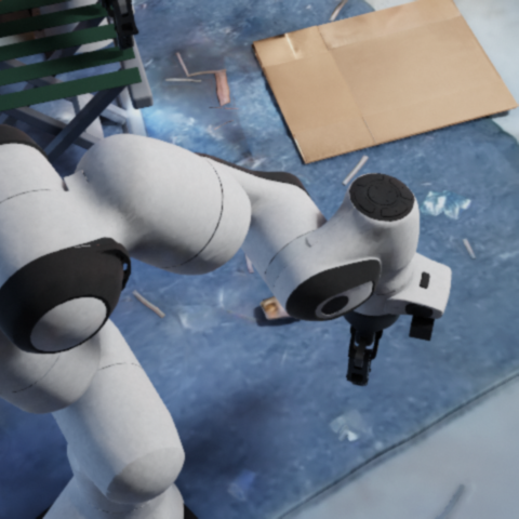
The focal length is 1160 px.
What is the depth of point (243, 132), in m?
1.918
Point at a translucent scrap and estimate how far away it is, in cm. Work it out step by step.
Pixel: (448, 201)
Edges: (424, 200), (468, 207)
Size in the image = sqrt((468 - 424)^2 + (207 - 200)^2) = 45 px
Actual size: about 6.8 cm
Depth = focal length * actual size / size in the image = 1160 * 6.8 / 45 = 175.3 cm
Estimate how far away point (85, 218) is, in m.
0.958
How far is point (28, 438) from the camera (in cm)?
163.1
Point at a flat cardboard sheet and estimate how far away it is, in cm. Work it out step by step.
Pixel: (430, 60)
Edges: (277, 103), (483, 48)
Size in the image = sqrt((483 - 277)^2 + (103 - 48)^2) = 213 px
Actual size: about 37.0 cm
Depth = focal length * actual size / size in the image = 1160 * 37.0 / 213 = 201.5 cm
